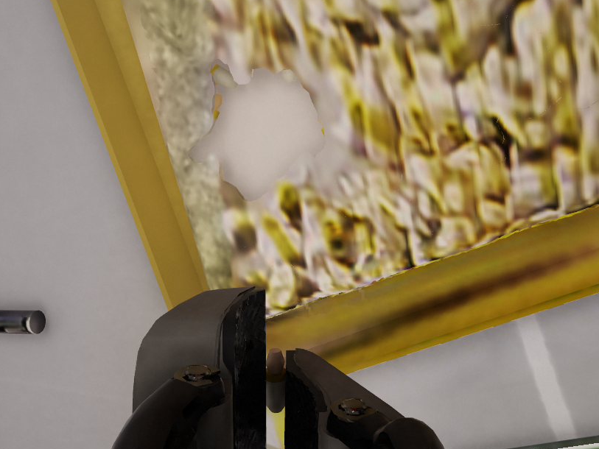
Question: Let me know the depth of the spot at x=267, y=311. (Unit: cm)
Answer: Roughly 28.0 centimeters from the viewpoint.

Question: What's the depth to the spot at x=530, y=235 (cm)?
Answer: I'd estimate 24.5 centimeters.

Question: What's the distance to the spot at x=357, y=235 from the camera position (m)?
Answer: Its depth is about 0.262 meters.

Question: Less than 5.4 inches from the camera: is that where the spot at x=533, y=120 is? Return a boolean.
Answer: false

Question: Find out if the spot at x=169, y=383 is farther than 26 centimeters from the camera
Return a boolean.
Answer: false

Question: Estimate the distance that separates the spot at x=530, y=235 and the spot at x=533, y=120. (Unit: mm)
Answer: Somewhere around 37 millimeters.

